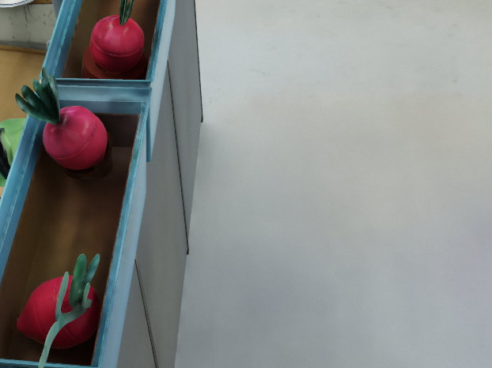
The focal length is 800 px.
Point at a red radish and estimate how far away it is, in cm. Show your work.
Location: (88, 145)
Opposite edges: (43, 142), (79, 106)
Span in the image = √((79 - 43)² + (142 - 106)²) = 51 px
Real span ≈ 4.1 cm
Depth = focal length × real span / span in the image = 800 × 4.1 / 51 = 64.3 cm
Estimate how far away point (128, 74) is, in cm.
74.5
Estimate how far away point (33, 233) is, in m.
0.639
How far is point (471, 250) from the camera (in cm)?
139.7
